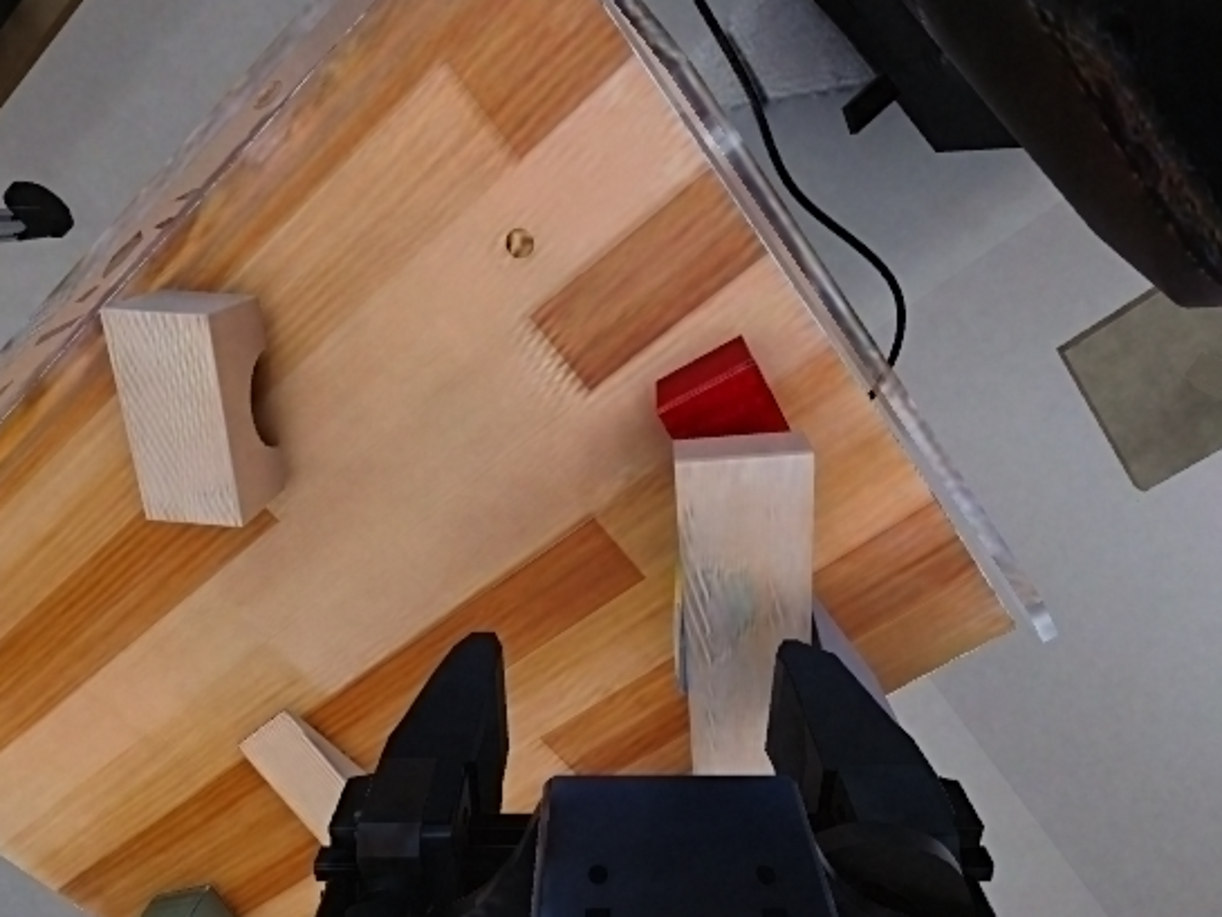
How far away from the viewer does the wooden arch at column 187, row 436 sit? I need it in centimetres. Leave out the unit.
21.2
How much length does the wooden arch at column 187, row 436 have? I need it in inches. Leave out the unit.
2.6
